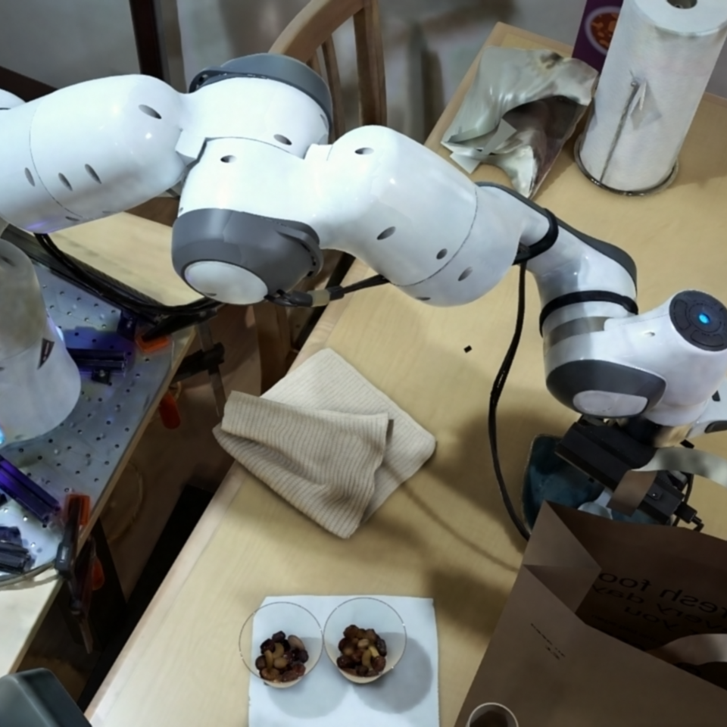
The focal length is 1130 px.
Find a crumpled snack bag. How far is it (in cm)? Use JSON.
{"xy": [502, 85], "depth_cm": 163.8}
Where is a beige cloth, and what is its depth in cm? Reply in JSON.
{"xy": [303, 445], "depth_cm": 136.2}
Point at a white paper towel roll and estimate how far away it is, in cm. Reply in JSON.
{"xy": [659, 64], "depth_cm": 147.4}
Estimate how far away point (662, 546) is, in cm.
101.5
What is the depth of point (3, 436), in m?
1.289
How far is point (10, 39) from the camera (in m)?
2.596
